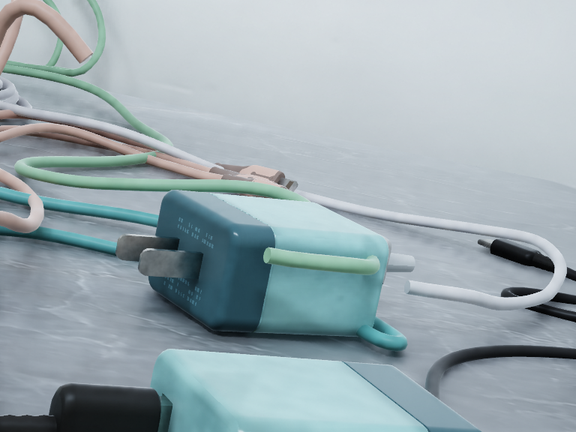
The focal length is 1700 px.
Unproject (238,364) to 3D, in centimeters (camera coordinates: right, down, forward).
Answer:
(-0.8, 2.4, 28.1)

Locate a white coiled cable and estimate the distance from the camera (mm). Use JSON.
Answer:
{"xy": [543, 246], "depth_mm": 532}

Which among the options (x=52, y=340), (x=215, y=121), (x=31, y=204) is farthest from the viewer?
(x=215, y=121)

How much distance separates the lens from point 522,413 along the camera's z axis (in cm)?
38.5

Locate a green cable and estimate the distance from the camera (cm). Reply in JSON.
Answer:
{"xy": [205, 185], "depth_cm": 48.7}

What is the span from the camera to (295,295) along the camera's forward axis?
0.405 meters

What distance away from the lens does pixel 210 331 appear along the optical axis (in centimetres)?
40.2

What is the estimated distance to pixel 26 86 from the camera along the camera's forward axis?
0.737 m

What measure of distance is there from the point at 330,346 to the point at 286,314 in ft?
0.045

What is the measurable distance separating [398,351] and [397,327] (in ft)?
0.080

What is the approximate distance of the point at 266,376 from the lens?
0.911ft

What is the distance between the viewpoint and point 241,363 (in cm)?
28.2

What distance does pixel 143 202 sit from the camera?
0.539 m

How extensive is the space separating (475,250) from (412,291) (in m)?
0.138

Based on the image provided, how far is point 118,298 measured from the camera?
1.364ft

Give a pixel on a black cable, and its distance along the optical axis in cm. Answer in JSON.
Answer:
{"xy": [502, 349], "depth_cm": 43.1}

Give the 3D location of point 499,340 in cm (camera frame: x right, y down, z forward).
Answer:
(5.6, 3.3, 44.9)

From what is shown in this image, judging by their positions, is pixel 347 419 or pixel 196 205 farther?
pixel 196 205

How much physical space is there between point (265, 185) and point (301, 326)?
7.9 cm

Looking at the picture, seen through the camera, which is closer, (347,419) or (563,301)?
(347,419)
